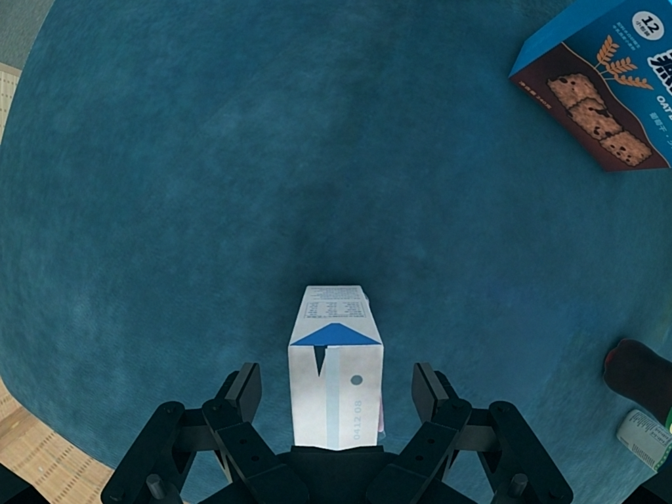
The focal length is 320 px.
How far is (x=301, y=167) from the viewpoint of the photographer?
22.1 centimetres

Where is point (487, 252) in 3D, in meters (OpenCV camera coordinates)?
(0.119, 0.001, 0.231)

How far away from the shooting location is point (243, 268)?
0.23m

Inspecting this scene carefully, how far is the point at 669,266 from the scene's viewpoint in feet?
0.78

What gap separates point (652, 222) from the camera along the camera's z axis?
0.754 feet

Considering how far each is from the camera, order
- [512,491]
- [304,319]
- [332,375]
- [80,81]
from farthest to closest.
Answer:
[80,81], [304,319], [332,375], [512,491]

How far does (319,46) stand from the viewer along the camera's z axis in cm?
20.8

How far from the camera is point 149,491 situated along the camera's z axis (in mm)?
65

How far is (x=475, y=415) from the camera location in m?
0.11

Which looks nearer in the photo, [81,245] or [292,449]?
[292,449]

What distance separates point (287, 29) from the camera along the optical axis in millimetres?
205

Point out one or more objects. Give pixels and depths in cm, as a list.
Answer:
- soda bottle (633, 371): 20.2 cm
- white carton (321, 395): 13.0 cm

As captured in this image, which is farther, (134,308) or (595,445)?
(595,445)

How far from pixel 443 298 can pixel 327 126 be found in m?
0.16

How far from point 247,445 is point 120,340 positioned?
9.11 inches

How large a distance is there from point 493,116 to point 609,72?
0.10 metres

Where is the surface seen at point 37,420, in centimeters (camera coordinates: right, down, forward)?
(-80.9, 45.9, 49.6)

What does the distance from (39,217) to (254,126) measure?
9.77 inches
